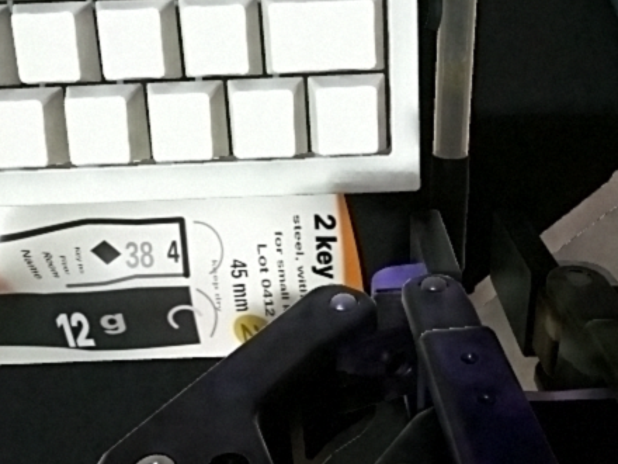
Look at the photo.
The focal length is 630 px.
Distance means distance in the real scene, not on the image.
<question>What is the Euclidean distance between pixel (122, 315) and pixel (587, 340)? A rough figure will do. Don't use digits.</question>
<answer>fourteen centimetres</answer>
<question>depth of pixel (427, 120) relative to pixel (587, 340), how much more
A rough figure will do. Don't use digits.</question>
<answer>eight centimetres</answer>
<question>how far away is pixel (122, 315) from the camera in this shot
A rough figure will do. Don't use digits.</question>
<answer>twenty centimetres</answer>
